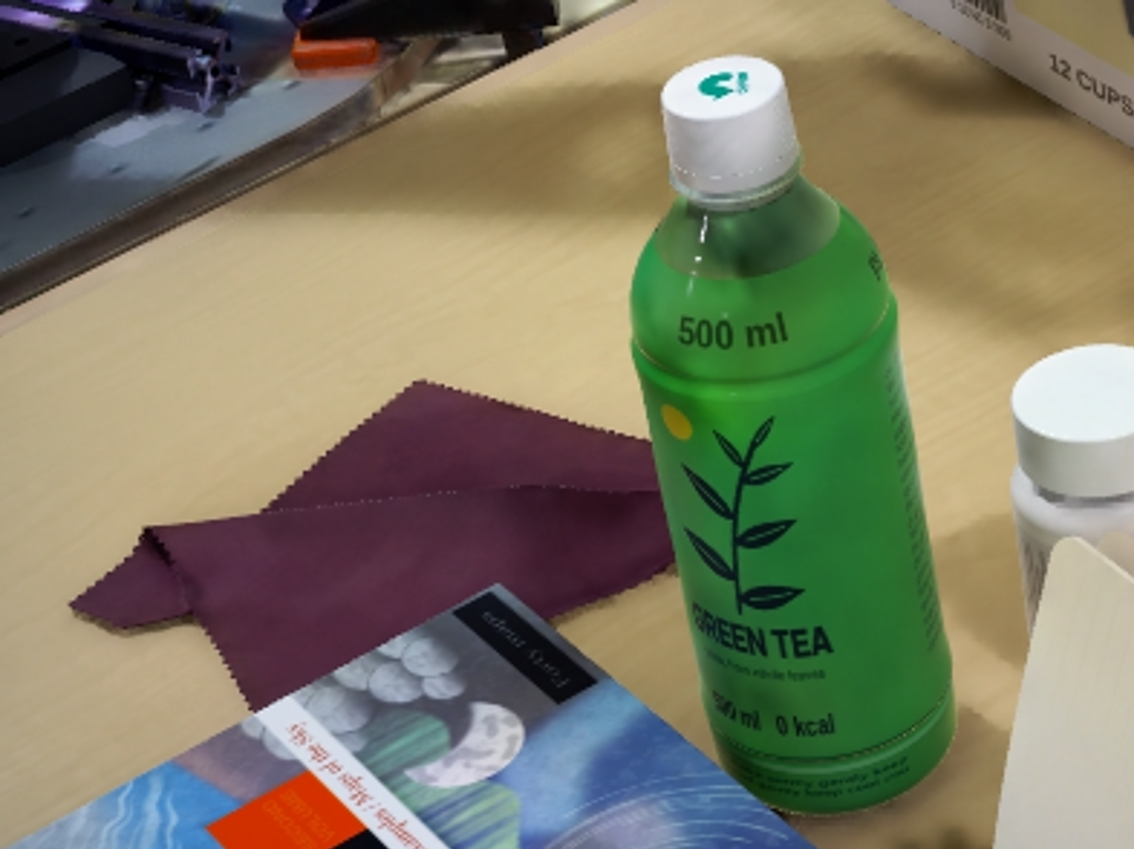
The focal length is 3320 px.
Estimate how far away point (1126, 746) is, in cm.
71.6
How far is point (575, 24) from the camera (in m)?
1.358
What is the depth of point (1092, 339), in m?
1.049
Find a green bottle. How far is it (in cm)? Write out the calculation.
Pixel: (849, 558)
Opposite edges: (663, 505), (920, 465)
Apparent span = sqrt((920 - 663)^2 + (505 - 465)^2) = 260 px
True span ≈ 6.6 cm
Distance from the camera = focal length * true span / apparent span = 3320 * 6.6 / 260 = 84.3 cm
